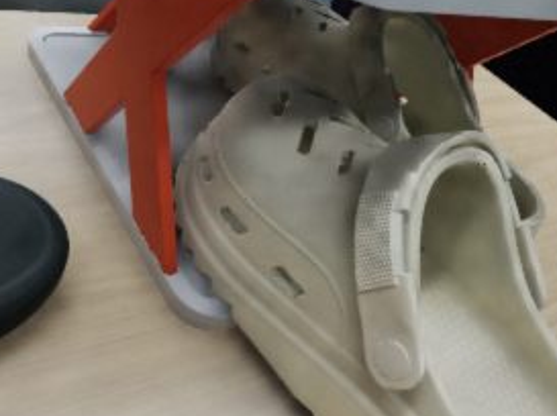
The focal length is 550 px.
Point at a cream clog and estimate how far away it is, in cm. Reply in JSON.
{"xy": [319, 233], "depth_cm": 22.1}
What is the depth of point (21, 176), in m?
0.295
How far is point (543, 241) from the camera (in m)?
0.412
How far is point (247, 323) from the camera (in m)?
0.244
